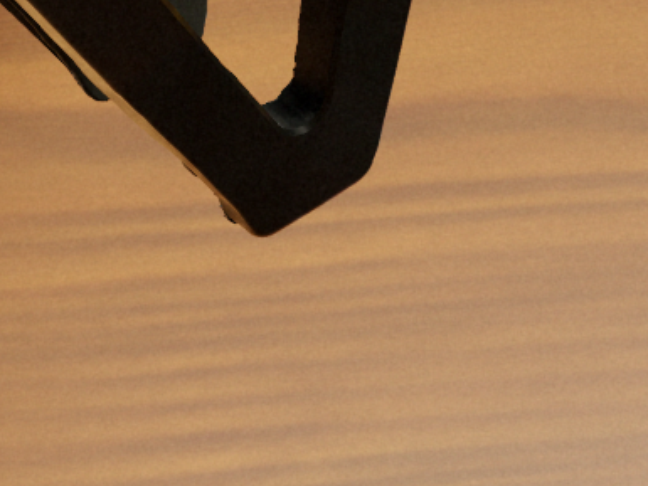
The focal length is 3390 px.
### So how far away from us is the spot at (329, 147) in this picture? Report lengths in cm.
Approximately 35.6 cm.

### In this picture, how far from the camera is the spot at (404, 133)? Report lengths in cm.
Approximately 57.1 cm.

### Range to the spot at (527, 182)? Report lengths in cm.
Approximately 56.0 cm.

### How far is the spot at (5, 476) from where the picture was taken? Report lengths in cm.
Approximately 50.6 cm.

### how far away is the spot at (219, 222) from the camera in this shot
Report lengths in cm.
Approximately 55.3 cm.

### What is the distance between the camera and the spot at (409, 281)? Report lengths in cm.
Approximately 54.0 cm.

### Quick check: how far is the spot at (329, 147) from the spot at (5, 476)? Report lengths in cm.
Approximately 16.3 cm.

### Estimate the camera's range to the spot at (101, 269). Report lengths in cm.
Approximately 54.3 cm.

